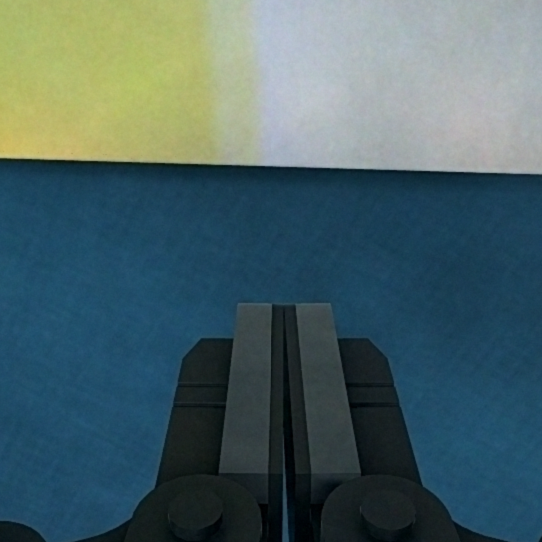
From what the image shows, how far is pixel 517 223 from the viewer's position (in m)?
0.138

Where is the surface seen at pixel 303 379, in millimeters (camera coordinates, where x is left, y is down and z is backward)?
(-4, 13, -92)

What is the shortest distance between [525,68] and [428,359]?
2.38 inches

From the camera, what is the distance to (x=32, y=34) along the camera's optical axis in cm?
12.6

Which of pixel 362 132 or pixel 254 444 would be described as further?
pixel 362 132

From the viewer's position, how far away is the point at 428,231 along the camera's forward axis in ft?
0.462

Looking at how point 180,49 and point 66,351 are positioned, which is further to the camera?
point 66,351

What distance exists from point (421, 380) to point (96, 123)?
0.267 feet

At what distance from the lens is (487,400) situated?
156mm

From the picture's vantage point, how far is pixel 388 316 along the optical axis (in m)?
0.150

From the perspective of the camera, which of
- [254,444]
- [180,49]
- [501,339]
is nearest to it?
[254,444]

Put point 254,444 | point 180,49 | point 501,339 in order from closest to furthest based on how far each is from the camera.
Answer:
point 254,444 → point 180,49 → point 501,339

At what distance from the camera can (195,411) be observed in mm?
93

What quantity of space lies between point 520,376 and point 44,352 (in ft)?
0.321

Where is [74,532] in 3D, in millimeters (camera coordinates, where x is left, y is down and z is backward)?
(46, 62, -183)

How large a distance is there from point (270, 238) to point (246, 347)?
0.160 ft

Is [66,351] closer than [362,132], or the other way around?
[362,132]

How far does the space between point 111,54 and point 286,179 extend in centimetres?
3.8

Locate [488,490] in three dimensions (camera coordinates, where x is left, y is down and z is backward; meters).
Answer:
(-0.047, 0.047, -0.167)

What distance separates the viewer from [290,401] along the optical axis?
0.089m

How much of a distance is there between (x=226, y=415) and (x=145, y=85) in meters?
0.066

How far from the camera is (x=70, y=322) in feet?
0.514

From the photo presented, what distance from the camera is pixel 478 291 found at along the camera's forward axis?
145 mm
